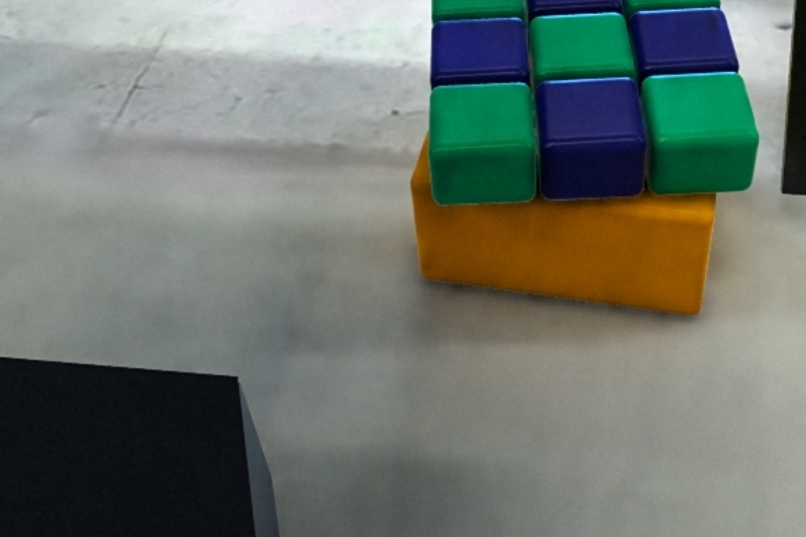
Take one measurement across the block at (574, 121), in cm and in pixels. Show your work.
True span ≈ 18.3 cm
Edges: (428, 106), (758, 140)
Span in pixels = √((758 − 428)² + (140 − 106)²) = 332 px
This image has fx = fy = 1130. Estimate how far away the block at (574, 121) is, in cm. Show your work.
Depth = focal length × true span / span in pixels = 1130 × 18.3 / 332 = 62.3 cm
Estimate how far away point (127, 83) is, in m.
0.887
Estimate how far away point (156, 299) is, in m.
0.724
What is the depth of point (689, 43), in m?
0.675
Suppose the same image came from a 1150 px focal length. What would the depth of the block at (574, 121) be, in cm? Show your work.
Depth = focal length × true span / span in pixels = 1150 × 18.3 / 332 = 63.4 cm
